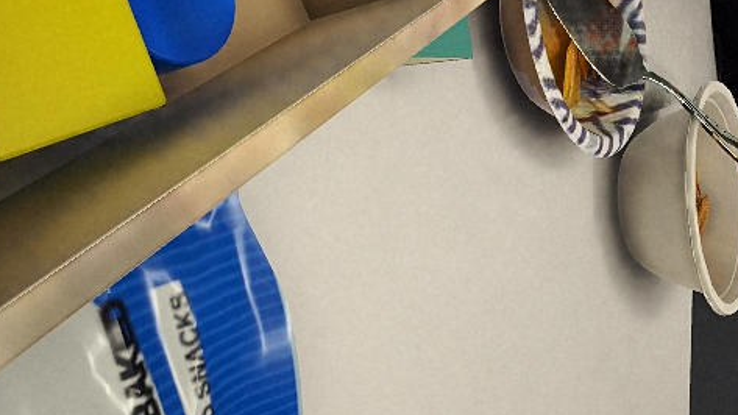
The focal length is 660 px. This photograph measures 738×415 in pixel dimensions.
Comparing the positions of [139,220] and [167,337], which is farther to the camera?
[167,337]

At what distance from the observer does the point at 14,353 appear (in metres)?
0.072

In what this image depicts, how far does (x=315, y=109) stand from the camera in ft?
0.345

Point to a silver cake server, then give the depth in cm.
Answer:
[603,39], 36.7 cm

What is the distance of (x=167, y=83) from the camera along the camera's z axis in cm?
15.1

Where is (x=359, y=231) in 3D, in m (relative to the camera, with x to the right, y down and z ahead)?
(-0.004, 0.009, 0.259)

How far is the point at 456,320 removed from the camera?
30.4cm

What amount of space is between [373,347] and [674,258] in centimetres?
24.2

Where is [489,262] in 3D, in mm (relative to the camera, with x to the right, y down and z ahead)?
(59, 27, 326)

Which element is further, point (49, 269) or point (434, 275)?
point (434, 275)

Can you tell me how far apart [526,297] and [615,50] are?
0.489ft

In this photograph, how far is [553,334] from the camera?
1.218 ft

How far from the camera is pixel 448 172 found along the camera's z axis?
30.4cm

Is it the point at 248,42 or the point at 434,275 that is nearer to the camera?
the point at 248,42

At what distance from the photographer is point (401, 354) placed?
27.4 cm

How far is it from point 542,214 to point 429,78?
0.384 feet

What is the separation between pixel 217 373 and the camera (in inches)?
6.60

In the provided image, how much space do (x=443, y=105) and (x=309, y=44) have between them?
0.163 m
